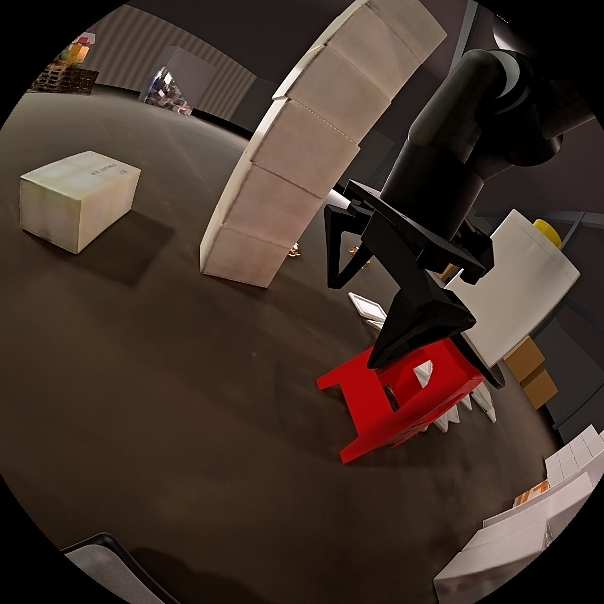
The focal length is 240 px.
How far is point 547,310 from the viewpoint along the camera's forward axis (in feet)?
1.12

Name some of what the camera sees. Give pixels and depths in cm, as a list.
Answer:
- foam box tower [282, 215]: 90.3 cm
- white box [73, 211]: 49.8 cm
- red plastic stool [434, 398]: 52.0 cm

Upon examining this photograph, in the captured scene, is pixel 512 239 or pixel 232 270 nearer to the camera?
pixel 512 239

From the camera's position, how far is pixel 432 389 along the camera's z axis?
0.54 m

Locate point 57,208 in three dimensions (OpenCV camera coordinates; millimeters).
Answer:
(-846, -322, 468)

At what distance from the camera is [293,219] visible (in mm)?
932

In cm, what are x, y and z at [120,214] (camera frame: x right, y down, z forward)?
(-87.0, -42.0, 86.3)

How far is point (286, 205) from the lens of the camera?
2.872 ft

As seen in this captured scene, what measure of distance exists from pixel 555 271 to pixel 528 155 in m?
0.54

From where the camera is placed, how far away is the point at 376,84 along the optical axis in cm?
58.6

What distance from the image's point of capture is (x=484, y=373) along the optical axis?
0.42 m

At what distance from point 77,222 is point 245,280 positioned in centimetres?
76.5

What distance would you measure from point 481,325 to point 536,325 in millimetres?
149

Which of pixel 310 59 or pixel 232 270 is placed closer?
pixel 310 59

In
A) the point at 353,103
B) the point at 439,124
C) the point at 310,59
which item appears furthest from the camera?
the point at 353,103

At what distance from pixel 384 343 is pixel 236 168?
0.99m

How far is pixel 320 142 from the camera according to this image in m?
0.71

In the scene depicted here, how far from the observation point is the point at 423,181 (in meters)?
0.11
